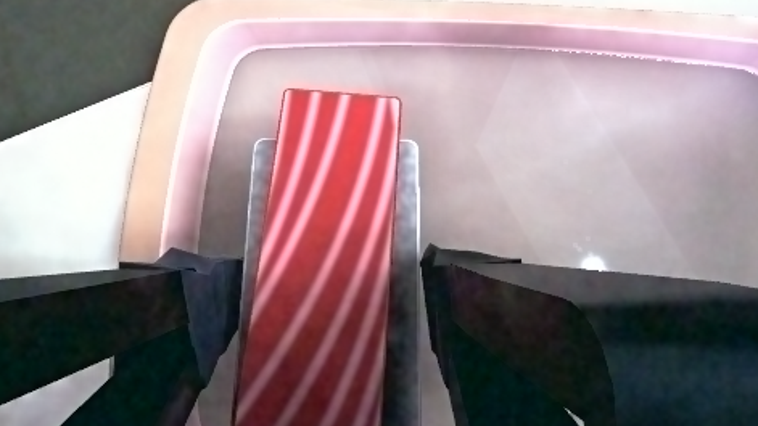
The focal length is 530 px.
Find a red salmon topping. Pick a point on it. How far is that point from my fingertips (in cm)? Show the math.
Where the fingertips would meet: pixel (334, 268), depth: about 11.9 cm
Red salmon topping: pixel (288, 383), depth: about 9.2 cm
Ahead = object depth - fingertip depth = 9.2 - 11.9 = -2.7 cm
Right of the fingertips: about -0.6 cm
Down from the fingertips: about 1.6 cm
Distance = sqrt(ahead^2 + right^2 + down^2) = sqrt((-2.7)^2 + (-0.6)^2 + 1.6^2) = 3.2 cm
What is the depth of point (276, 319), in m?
0.094
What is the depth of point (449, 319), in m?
0.091
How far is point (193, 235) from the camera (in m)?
0.156
